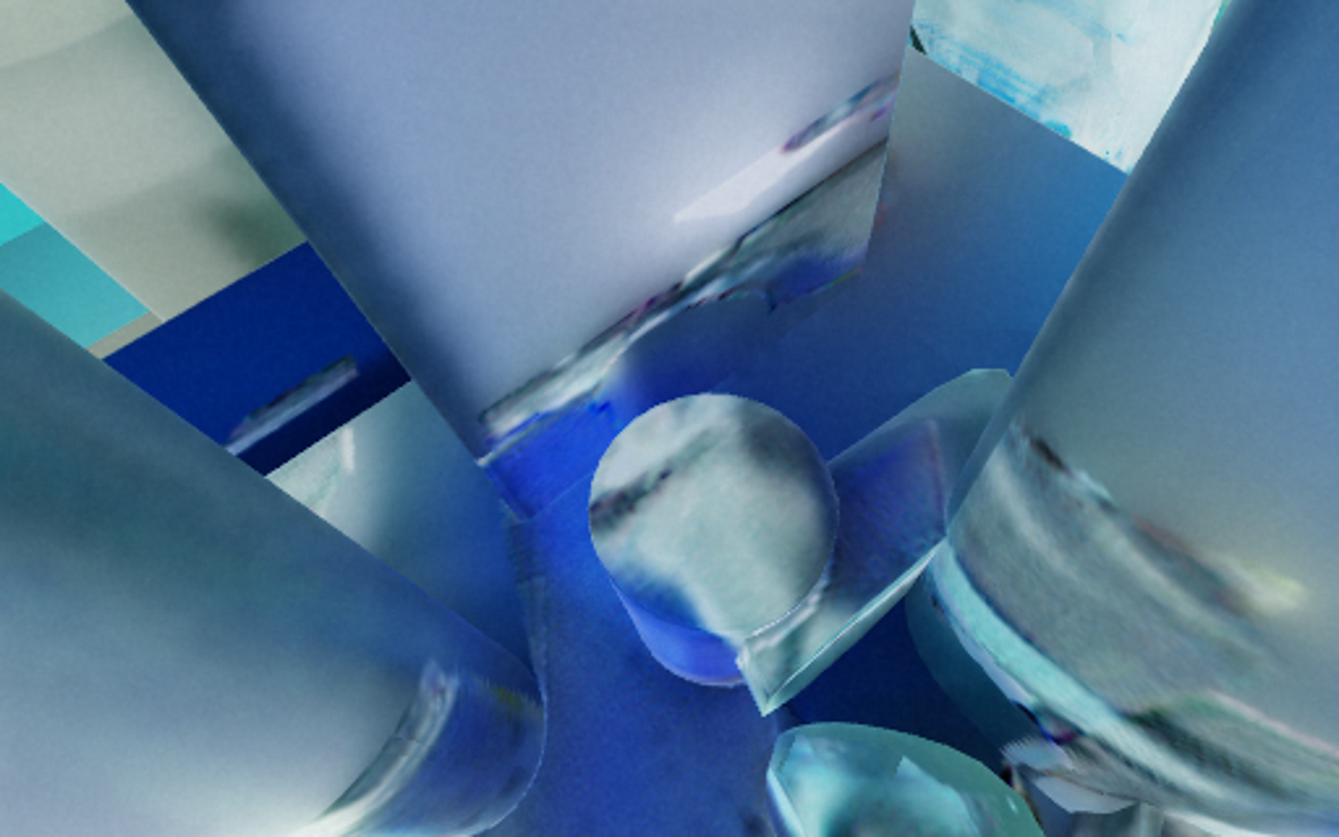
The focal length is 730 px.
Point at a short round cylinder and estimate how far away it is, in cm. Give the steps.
Location: (715, 516)
Edges: (633, 619), (788, 418)
Span in the image = √((788 - 633)² + (619 - 418)²) = 254 px
Physical span ≈ 4.7 cm
Depth = focal length × physical span / span in the image = 730 × 4.7 / 254 = 13.5 cm
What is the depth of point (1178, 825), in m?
0.12
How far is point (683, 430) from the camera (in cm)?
14.0
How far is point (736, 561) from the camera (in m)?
0.13
